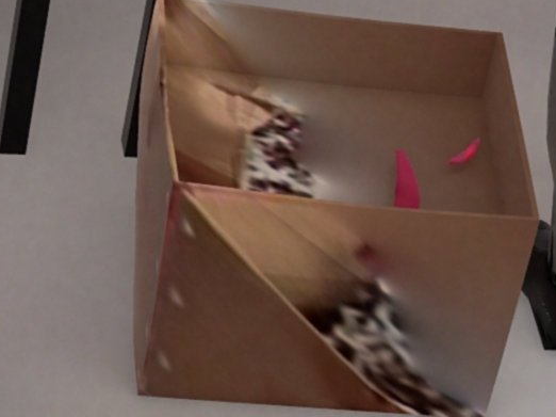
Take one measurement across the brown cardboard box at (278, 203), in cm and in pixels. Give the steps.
True size ~ 41.1 cm
Edge pixels: (135, 194), (539, 221)
Size in the image = sqrt((539 - 135)**2 + (221 - 194)**2) = 405 px
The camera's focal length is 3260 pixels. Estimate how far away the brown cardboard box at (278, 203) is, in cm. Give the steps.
Distance = focal length * true size / size in the image = 3260 * 41.1 / 405 = 330.8 cm
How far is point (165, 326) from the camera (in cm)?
326.4
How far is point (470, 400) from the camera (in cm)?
336.9
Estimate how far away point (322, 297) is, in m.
3.256
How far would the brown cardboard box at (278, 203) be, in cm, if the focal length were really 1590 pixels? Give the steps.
Distance = focal length * true size / size in the image = 1590 * 41.1 / 405 = 161.4 cm
